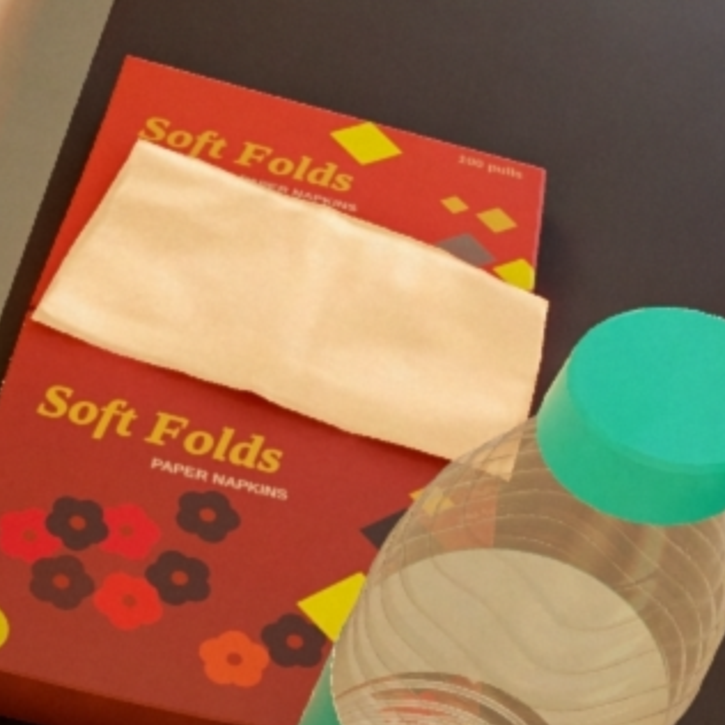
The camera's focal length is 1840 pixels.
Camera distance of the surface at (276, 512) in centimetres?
46.9
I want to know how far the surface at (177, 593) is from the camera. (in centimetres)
44.9
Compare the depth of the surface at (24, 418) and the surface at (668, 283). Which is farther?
surface at (668, 283)
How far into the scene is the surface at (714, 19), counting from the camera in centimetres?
66.6
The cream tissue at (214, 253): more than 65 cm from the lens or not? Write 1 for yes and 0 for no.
0
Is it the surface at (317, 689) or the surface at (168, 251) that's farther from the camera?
surface at (168, 251)
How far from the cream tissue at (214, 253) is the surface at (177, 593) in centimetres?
10.8
